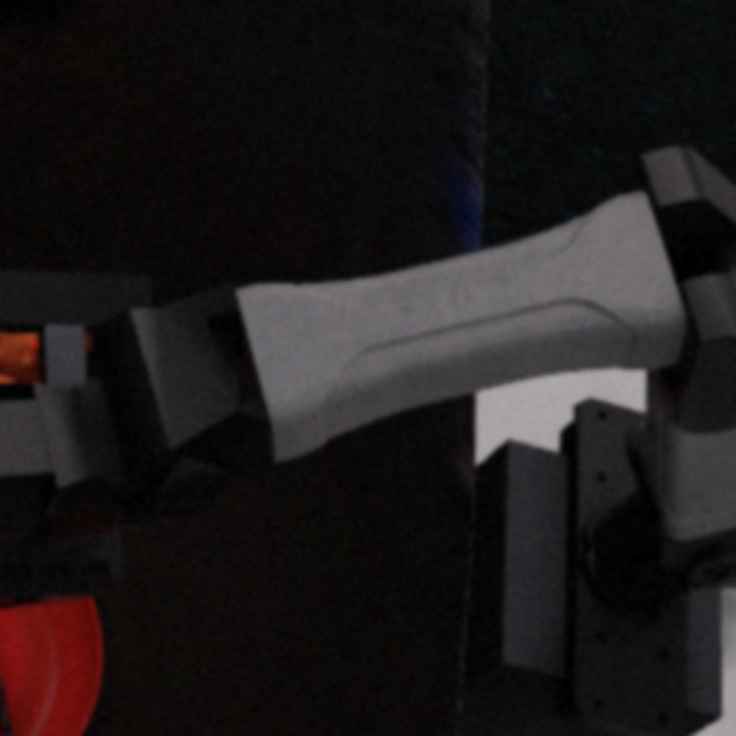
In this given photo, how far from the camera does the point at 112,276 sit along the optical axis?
54.59 inches

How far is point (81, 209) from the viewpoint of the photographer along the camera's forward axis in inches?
64.47

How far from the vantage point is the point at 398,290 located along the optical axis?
1249 millimetres

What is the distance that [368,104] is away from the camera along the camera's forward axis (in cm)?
176.2

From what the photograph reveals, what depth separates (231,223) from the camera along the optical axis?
167.9 centimetres

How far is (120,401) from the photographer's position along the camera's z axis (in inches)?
48.81

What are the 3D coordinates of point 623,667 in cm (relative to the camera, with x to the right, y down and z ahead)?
(14.1, 16.5, 164.3)

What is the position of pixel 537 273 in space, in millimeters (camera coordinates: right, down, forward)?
(71, -39, 1250)

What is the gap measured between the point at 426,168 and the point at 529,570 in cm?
25.6

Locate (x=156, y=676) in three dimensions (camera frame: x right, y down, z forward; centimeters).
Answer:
(-10.9, 16.0, 153.0)

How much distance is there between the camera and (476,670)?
1660 millimetres

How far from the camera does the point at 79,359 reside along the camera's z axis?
1.372 metres

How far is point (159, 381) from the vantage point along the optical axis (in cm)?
123.4
